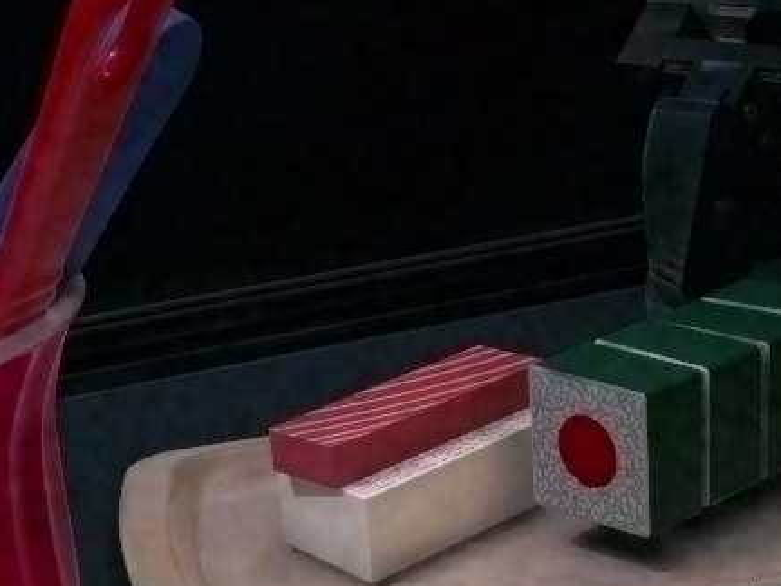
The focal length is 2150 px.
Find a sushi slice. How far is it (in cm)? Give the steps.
Location: (649, 471)
Edge pixels: (613, 527), (615, 349)
Span in the image = √((615 - 613)² + (527 - 349)²) = 178 px
Real span ≈ 4.3 cm
Depth = focal length · real span / span in the image = 2150 · 4.3 / 178 = 51.9 cm
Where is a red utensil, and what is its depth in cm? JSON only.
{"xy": [24, 274], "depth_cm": 35.6}
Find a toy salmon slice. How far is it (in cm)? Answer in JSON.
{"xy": [496, 386], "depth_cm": 54.8}
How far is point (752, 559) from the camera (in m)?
0.518
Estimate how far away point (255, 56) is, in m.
0.700
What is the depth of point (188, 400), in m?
0.674
